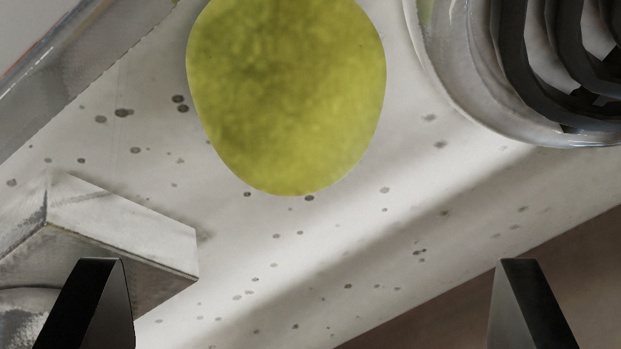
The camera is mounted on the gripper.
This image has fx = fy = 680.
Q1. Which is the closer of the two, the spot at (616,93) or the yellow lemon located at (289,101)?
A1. The yellow lemon located at (289,101).

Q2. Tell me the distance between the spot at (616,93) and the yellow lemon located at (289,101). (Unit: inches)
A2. Approximately 3.5 in.

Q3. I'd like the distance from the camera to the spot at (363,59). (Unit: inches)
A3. Approximately 4.8 in.

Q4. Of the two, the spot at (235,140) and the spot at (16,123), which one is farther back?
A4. The spot at (16,123).

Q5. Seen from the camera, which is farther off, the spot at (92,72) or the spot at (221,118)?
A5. The spot at (92,72).

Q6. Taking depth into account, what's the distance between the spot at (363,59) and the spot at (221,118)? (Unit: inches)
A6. Approximately 1.1 in.

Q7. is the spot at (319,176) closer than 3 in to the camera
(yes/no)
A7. No.

